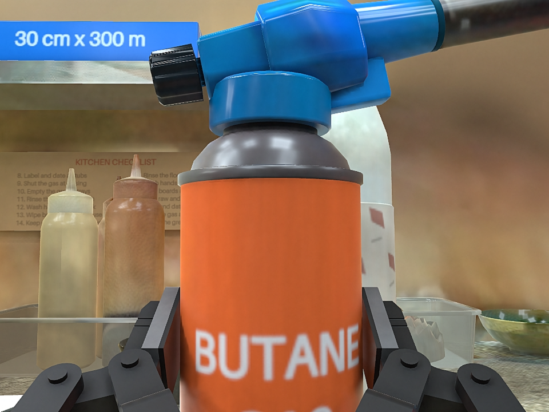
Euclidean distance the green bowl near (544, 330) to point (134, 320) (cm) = 48.2
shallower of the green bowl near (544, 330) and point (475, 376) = point (475, 376)
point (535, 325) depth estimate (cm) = 60.1
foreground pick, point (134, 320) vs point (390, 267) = point (390, 267)
